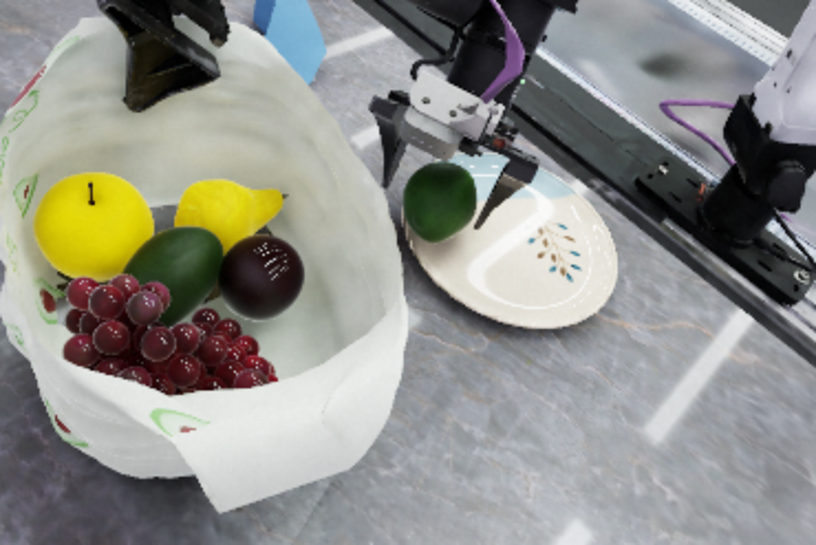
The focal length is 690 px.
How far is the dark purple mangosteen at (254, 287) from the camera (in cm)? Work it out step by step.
Physical span: about 6.3 cm
Opposite edges: (240, 317), (280, 238)
Span in the image = sqrt((280 - 240)^2 + (317 - 238)^2) = 89 px
Distance = focal length * physical span / span in the image = 690 * 6.3 / 89 = 48.8 cm
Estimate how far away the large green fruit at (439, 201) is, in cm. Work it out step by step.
Physical span: about 6.5 cm
Opposite edges: (404, 201), (478, 201)
Span in the image = 478 - 404 = 74 px
Distance = focal length * physical span / span in the image = 690 * 6.5 / 74 = 60.6 cm
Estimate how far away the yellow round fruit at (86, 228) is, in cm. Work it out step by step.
Physical span: about 7.5 cm
Opposite edges: (51, 264), (131, 185)
Span in the image = sqrt((131 - 51)^2 + (264 - 185)^2) = 112 px
Distance = focal length * physical span / span in the image = 690 * 7.5 / 112 = 46.2 cm
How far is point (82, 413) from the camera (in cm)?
35.7
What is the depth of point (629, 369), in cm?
58.9
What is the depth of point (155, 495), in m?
0.43
